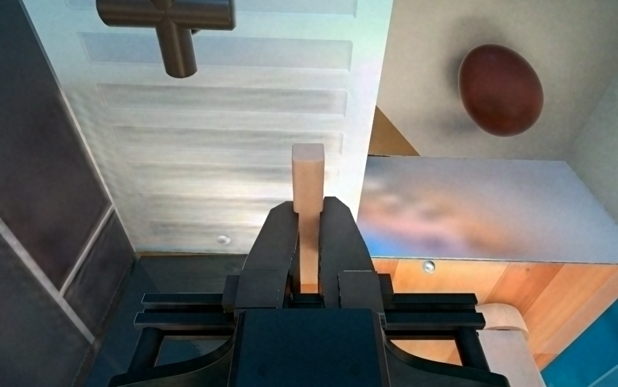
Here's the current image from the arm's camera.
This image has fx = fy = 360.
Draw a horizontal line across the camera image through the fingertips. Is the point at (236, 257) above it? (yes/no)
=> no
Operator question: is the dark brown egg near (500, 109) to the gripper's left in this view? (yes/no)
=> no
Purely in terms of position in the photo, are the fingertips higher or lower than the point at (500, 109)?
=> lower
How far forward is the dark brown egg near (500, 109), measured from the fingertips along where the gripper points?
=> 75 millimetres
